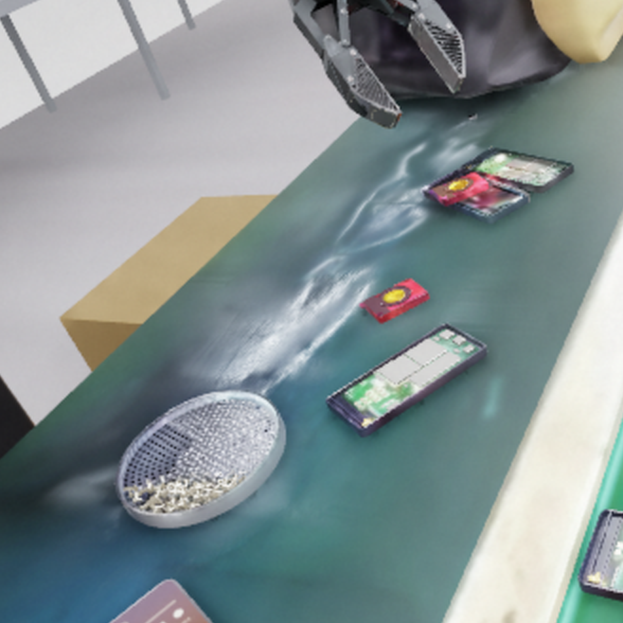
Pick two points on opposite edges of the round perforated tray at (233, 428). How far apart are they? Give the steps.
Actual span ≈ 11.9 cm
Edges: (125, 509), (276, 408)
Span in the image = √((276 − 125)² + (509 − 408)²) = 182 px
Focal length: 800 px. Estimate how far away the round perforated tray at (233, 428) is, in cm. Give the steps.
Depth = focal length × actual span ÷ span in the image = 800 × 11.9 ÷ 182 = 52.3 cm
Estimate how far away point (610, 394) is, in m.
0.50
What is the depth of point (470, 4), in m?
0.89
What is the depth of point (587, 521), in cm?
43.7
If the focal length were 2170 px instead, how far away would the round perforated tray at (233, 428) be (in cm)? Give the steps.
Depth = focal length × actual span ÷ span in the image = 2170 × 11.9 ÷ 182 = 141.9 cm
